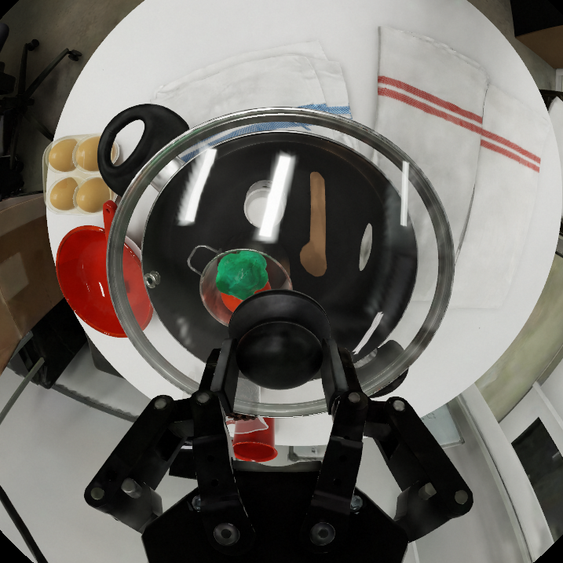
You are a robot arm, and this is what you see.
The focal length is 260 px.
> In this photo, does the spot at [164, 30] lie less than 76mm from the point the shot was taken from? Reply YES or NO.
NO
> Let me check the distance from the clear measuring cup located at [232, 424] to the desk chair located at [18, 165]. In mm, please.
1548
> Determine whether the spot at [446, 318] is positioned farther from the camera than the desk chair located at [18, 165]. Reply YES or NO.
NO
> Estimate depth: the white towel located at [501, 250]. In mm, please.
297
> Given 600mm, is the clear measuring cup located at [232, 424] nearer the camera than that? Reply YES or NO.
YES
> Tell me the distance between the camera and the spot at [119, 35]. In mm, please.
175
